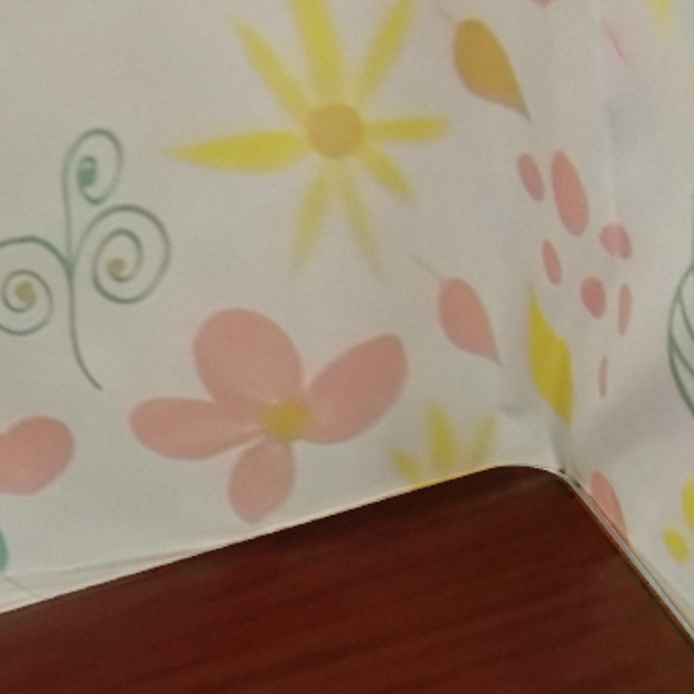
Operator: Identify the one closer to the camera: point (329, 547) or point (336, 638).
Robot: Pretty sure it's point (336, 638).
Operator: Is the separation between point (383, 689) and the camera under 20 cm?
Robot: No.
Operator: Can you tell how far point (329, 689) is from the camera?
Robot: Close to 32.6 cm.
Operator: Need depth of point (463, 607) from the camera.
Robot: That's 35.4 cm.
